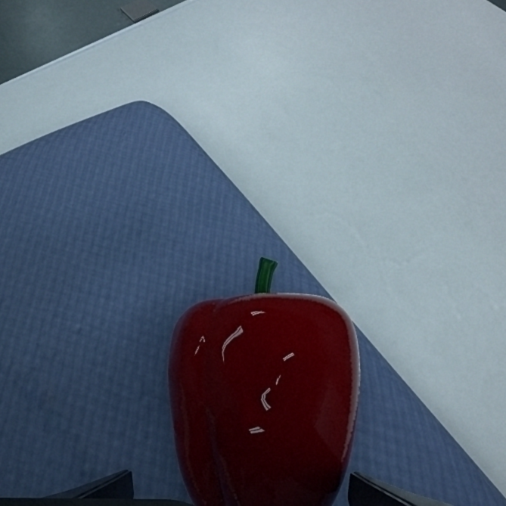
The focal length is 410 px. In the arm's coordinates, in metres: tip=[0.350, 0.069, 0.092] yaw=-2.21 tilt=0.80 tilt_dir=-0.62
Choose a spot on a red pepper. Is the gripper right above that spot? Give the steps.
Red pepper: at (280, 368)
Going straight down, the gripper lands at: (243, 472)
Offset right in the image: about 0.013 m
Offset up in the image: about 0.033 m
Image right, in the arm's axes = (cos(yaw), sin(yaw)) = (cos(-2.21), sin(-2.21)) = (-0.597, -0.803)
Image up, in the arm's axes = (-sin(yaw), cos(yaw)) = (0.803, -0.597)
Move = offset right * image right + offset up * image up = 0.013 * (-0.597, -0.803) + 0.033 * (0.803, -0.597) = (0.019, -0.030) m
Goal = tip + move = (0.350, 0.069) + (0.019, -0.030) = (0.369, 0.039) m
Distance to move = sqrt(0.019^2 + (-0.030)^2) = 0.036 m
Lined up (within 0.02 m)? 0.036 >= 0.02, so no
